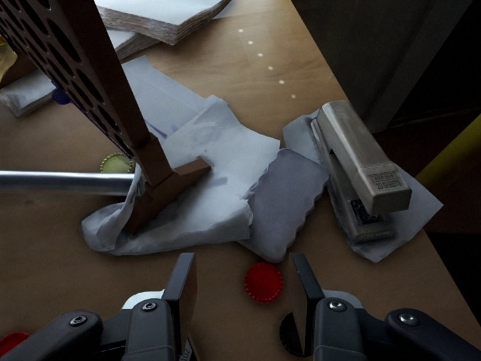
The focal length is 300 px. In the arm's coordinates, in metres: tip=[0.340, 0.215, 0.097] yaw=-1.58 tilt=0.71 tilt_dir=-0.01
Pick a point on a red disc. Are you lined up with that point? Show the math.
Red disc: pixel (261, 288)
Spot straight below the gripper: (241, 304)
Offset right in the image ≈ 0.016 m
Offset up in the image ≈ 0.011 m
Image right, in the arm's axes = (cos(yaw), sin(yaw)) = (cos(-1.58), sin(-1.58)) = (-0.009, -1.000)
Image up, in the arm's axes = (-sin(yaw), cos(yaw)) = (1.000, -0.009)
Move = offset right × image right + offset up × image up = 0.016 × (-0.009, -1.000) + 0.011 × (1.000, -0.009) = (0.011, -0.016) m
New position = tip + move = (0.340, 0.215) + (0.011, -0.016) = (0.351, 0.199) m
Length of the move = √(0.011² + (-0.016)²) = 0.019 m
Lined up (within 0.02 m)? 0.019 < 0.02, so yes
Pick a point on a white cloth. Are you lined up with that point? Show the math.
White cloth: pixel (199, 209)
Spot straight below the gripper: (241, 304)
Offset right in the image ≈ -0.040 m
Offset up in the image ≈ 0.081 m
Image right, in the arm's axes = (cos(yaw), sin(yaw)) = (cos(-1.58), sin(-1.58)) = (-0.009, -1.000)
Image up, in the arm's axes = (-sin(yaw), cos(yaw)) = (1.000, -0.009)
Move = offset right × image right + offset up × image up = -0.040 × (-0.009, -1.000) + 0.081 × (1.000, -0.009) = (0.081, 0.039) m
New position = tip + move = (0.340, 0.215) + (0.081, 0.039) = (0.421, 0.254) m
Length of the move = √(0.081² + 0.039²) = 0.090 m
Lined up (within 0.02 m)? 0.090 ≥ 0.02, so no
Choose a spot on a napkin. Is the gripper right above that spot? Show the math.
Napkin: pixel (419, 207)
Spot straight below the gripper: (241, 304)
Offset right in the image ≈ 0.167 m
Offset up in the image ≈ 0.084 m
Image right, in the arm's axes = (cos(yaw), sin(yaw)) = (cos(-1.58), sin(-1.58)) = (-0.009, -1.000)
Image up, in the arm's axes = (-sin(yaw), cos(yaw)) = (1.000, -0.009)
Move = offset right × image right + offset up × image up = 0.167 × (-0.009, -1.000) + 0.084 × (1.000, -0.009) = (0.082, -0.168) m
New position = tip + move = (0.340, 0.215) + (0.082, -0.168) = (0.422, 0.047) m
Length of the move = √(0.082² + (-0.168)²) = 0.187 m
Lined up (within 0.02 m)? 0.187 ≥ 0.02, so no
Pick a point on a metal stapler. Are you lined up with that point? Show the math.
Metal stapler: pixel (347, 163)
Spot straight below the gripper: (241, 304)
Offset right in the image ≈ 0.093 m
Offset up in the image ≈ 0.111 m
Image right, in the arm's axes = (cos(yaw), sin(yaw)) = (cos(-1.58), sin(-1.58)) = (-0.009, -1.000)
Image up, in the arm's axes = (-sin(yaw), cos(yaw)) = (1.000, -0.009)
Move = offset right × image right + offset up × image up = 0.093 × (-0.009, -1.000) + 0.111 × (1.000, -0.009) = (0.110, -0.094) m
New position = tip + move = (0.340, 0.215) + (0.110, -0.094) = (0.450, 0.121) m
Length of the move = √(0.110² + (-0.094)²) = 0.145 m
Lined up (within 0.02 m)? 0.145 ≥ 0.02, so no
